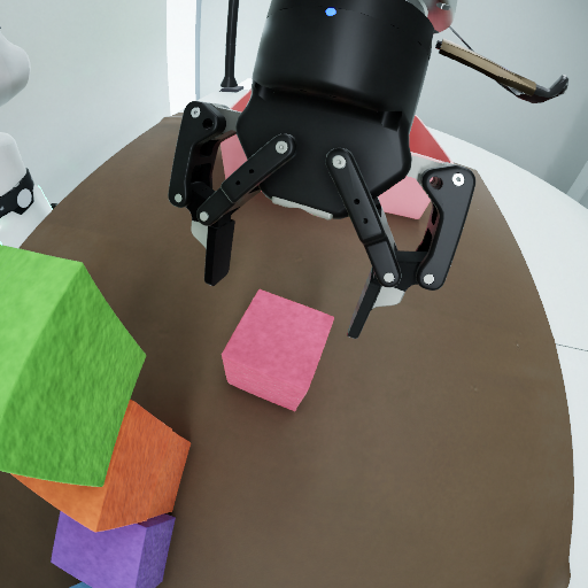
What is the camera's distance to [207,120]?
0.119 metres

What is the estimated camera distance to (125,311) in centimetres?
26.3

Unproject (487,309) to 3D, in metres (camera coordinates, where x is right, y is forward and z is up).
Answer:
(0.250, 0.315, -0.020)

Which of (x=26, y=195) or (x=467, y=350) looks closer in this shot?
(x=467, y=350)

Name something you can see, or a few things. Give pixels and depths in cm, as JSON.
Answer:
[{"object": "orange block", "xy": [137, 488], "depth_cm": 10.4}, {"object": "pink block", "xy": [273, 331], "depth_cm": 19.9}]

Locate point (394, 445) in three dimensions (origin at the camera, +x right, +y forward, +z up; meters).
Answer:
(0.086, 0.213, -0.129)

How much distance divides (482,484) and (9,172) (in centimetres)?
76.5

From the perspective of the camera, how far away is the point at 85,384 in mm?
72

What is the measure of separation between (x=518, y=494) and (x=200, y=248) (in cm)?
44.6

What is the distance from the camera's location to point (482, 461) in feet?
0.662

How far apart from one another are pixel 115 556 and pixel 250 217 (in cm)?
37.4

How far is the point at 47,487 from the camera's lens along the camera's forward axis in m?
0.069

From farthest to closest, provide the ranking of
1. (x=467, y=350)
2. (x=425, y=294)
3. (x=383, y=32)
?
(x=425, y=294), (x=467, y=350), (x=383, y=32)

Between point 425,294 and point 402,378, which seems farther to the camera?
point 425,294

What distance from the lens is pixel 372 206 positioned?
113 mm

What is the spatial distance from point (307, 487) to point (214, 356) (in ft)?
0.451

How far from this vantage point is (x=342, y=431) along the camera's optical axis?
218 mm

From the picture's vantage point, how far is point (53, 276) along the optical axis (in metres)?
0.062
